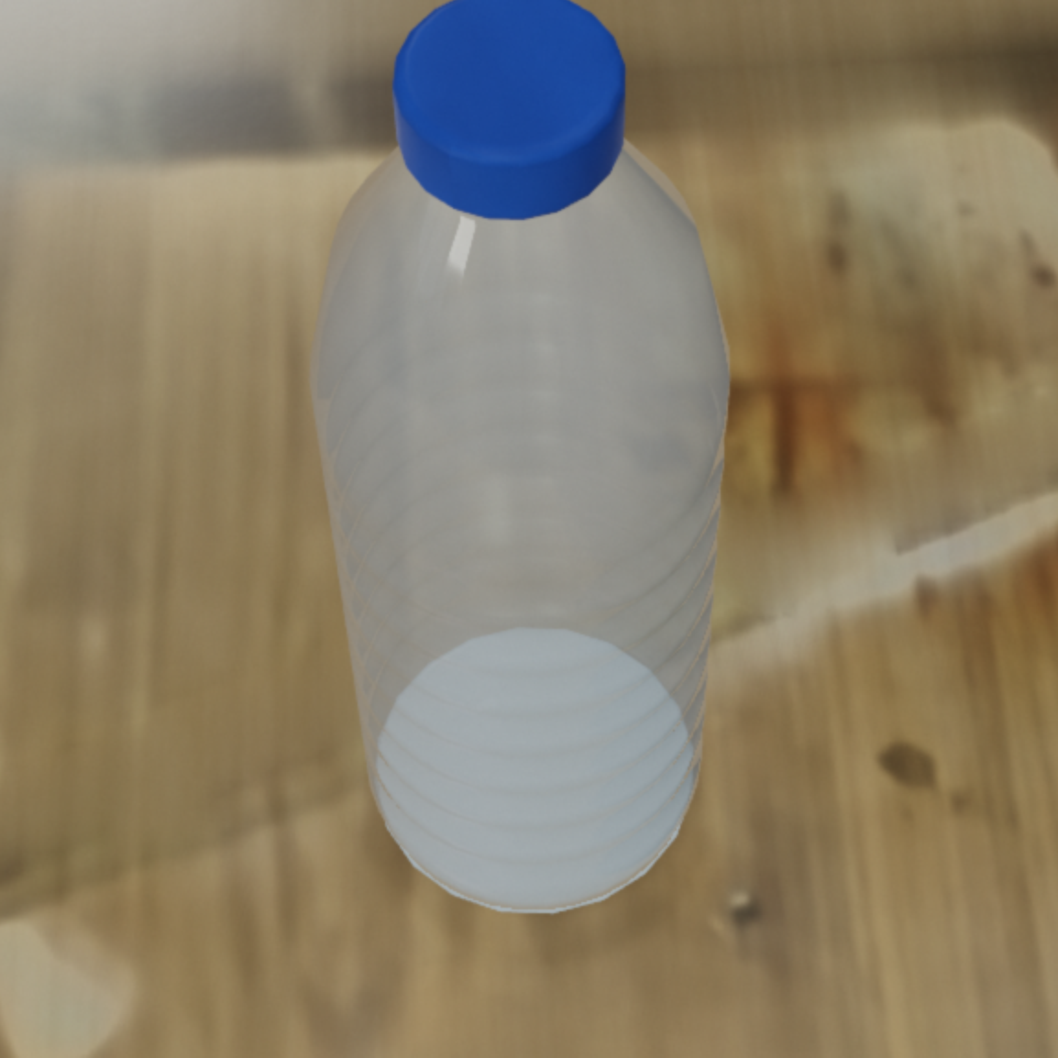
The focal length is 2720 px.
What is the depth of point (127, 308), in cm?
57.6
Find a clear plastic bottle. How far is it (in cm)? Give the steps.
Position in the image: (483, 721)
Edge pixels: (331, 533), (718, 521)
Apparent size = √((718 - 331)² + (533 - 521)²) = 387 px
Physical size ≈ 5.9 cm
Distance from the camera = focal length × physical size / apparent size = 2720 × 5.9 / 387 = 41.5 cm
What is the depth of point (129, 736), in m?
0.520
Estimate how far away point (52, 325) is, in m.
0.574
